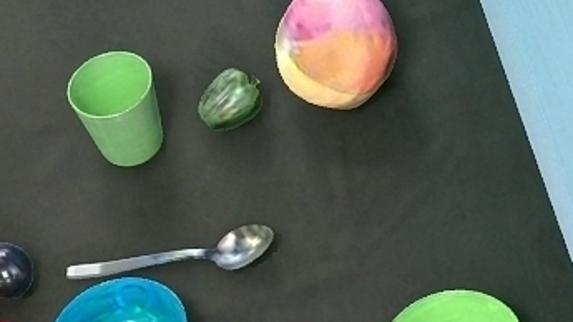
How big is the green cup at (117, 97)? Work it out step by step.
Physical size ≈ 9.9 cm
Edges: (92, 58), (154, 154)
Size in the image = √((154 − 92)² + (154 − 58)²) = 114 px
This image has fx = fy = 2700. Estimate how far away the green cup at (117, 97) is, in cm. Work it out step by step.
Distance = focal length × physical size ÷ size in the image = 2700 × 9.9 ÷ 114 = 234.5 cm
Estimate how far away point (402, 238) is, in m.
2.263
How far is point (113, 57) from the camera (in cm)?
234.5
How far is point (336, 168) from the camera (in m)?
2.323
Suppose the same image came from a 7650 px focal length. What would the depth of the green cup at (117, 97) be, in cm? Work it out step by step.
Distance = focal length × physical size ÷ size in the image = 7650 × 9.9 ÷ 114 = 664.3 cm
